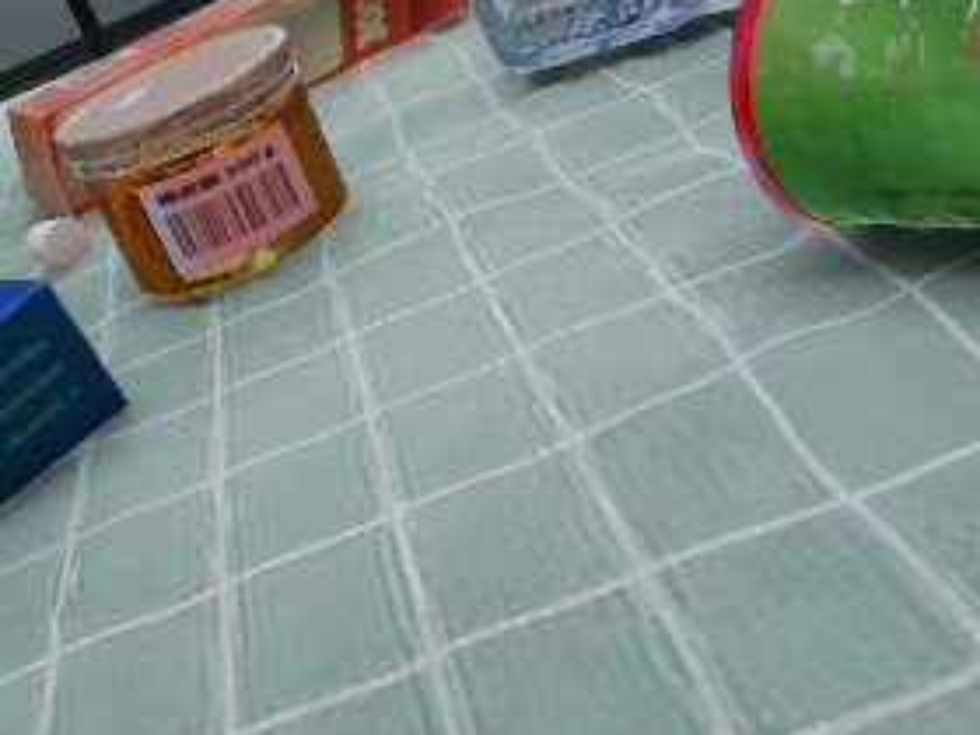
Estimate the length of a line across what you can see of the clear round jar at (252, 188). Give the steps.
Physical span ≈ 7.6 cm
Endpoints: (122, 251), (332, 151)
Apparent span = √((332 − 122)² + (251 − 151)²) = 233 px
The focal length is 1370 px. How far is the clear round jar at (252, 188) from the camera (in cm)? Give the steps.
Distance = focal length × physical span ÷ apparent span = 1370 × 7.6 ÷ 233 = 44.7 cm
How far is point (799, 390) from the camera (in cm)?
26.2
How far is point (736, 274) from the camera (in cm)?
31.4
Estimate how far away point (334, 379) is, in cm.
35.0
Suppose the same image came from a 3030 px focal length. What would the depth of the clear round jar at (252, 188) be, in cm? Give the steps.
Distance = focal length × physical span ÷ apparent span = 3030 × 7.6 ÷ 233 = 98.8 cm
